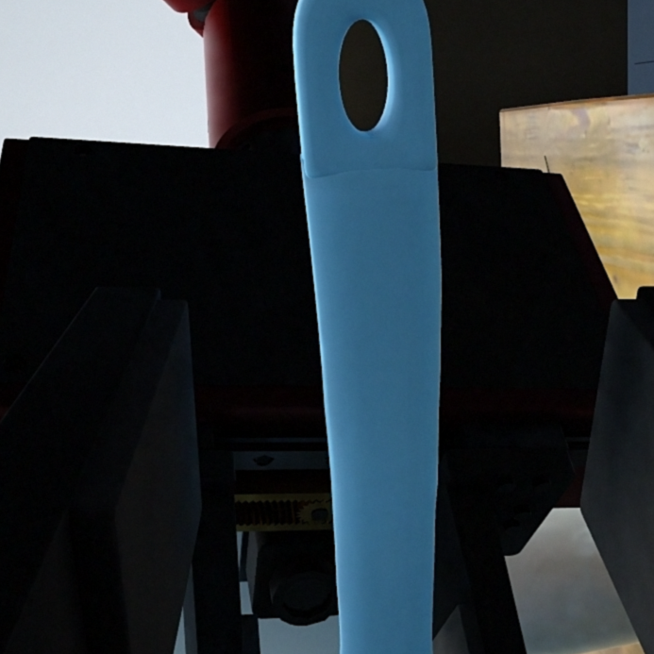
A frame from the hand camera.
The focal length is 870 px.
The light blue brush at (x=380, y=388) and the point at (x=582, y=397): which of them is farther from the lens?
The point at (x=582, y=397).
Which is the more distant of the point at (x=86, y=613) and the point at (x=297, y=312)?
The point at (x=297, y=312).
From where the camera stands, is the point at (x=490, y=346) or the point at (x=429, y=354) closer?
The point at (x=429, y=354).
